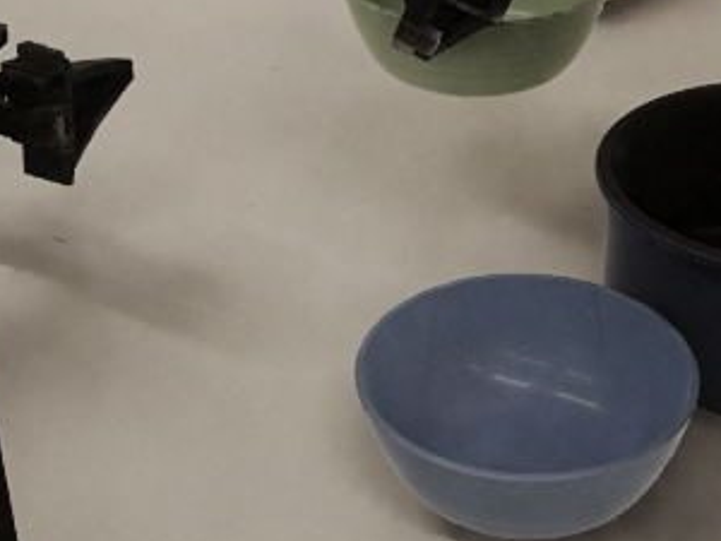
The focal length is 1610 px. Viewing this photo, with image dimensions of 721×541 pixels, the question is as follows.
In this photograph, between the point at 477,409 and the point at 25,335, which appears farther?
the point at 25,335

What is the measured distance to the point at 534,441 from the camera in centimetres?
68.1

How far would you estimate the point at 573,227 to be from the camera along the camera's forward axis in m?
0.833

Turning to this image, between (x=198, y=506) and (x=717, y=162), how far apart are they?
31.1 cm

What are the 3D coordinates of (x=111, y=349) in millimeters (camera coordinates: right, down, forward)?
(-117, 37, 756)

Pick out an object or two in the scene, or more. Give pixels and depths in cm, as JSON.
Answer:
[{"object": "blue bowl", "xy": [520, 369], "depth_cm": 70.1}]

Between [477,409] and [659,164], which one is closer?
[477,409]

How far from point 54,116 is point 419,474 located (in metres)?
0.220

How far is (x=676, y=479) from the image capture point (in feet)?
2.188

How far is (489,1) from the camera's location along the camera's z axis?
677 millimetres

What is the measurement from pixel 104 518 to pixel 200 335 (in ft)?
0.424

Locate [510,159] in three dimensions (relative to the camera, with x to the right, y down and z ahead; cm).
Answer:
(8.4, -6.2, 89.5)

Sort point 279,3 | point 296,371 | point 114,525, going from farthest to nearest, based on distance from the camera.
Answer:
point 279,3 > point 296,371 > point 114,525

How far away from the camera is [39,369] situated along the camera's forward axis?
2.446 feet

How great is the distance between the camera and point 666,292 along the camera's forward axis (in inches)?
26.74

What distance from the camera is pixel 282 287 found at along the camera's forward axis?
0.796 m

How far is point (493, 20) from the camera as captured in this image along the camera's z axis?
0.675m

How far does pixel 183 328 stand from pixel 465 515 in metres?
0.211
